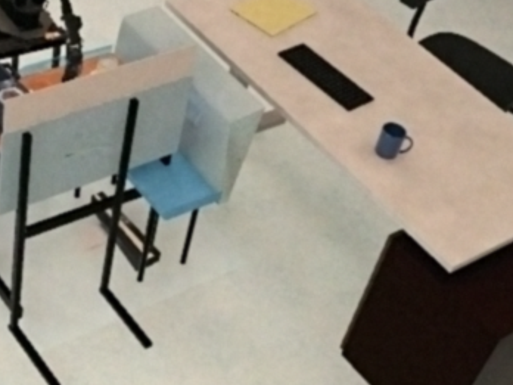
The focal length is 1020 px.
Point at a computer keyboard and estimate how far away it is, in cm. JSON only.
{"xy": [308, 64], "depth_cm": 356.5}
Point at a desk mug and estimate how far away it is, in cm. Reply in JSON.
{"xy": [391, 130], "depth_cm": 329.5}
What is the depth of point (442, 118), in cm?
349.9
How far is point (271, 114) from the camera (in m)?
4.50
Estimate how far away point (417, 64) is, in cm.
370.9
